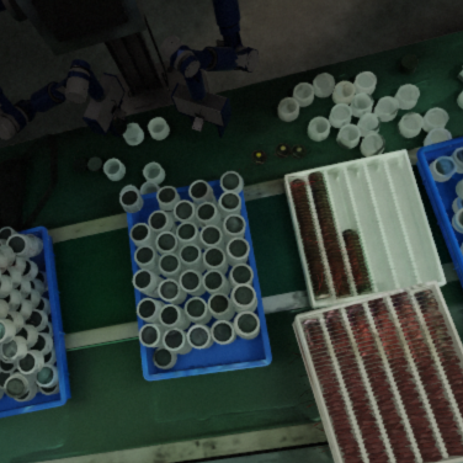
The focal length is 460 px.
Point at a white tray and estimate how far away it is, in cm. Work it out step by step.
Location: (398, 214)
Opposite edges: (296, 244), (426, 216)
Size in pixels = √((426 − 296)² + (244 − 216)²) = 133 px
Physical size ≈ 35.6 cm
Distance = focal length × physical size / size in pixels = 460 × 35.6 / 133 = 123.1 cm
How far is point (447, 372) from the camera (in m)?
1.07
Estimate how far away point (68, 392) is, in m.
1.38
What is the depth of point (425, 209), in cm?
132.2
